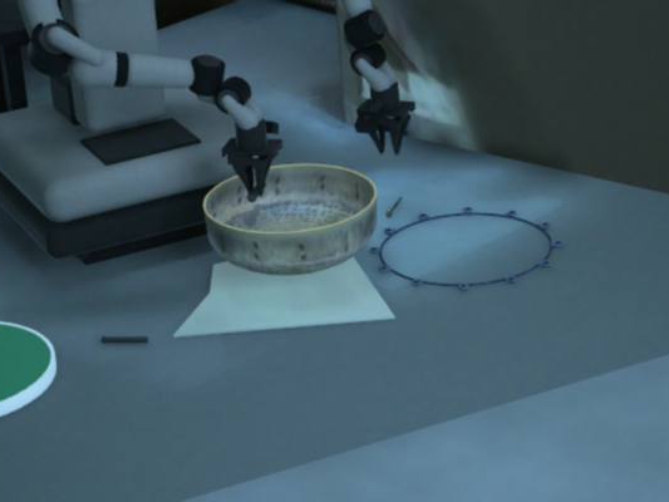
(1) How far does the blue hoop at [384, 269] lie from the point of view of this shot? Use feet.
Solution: approx. 14.4 ft
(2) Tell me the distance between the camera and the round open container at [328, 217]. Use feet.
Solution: approx. 14.8 ft
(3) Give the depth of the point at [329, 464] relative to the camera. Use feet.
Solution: approx. 12.3 ft
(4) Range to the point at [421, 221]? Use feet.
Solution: approx. 15.1 ft
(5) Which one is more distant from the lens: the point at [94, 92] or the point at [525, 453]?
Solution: the point at [94, 92]
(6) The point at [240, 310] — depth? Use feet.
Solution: approx. 14.0 ft
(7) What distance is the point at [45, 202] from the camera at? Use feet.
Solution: approx. 14.4 ft
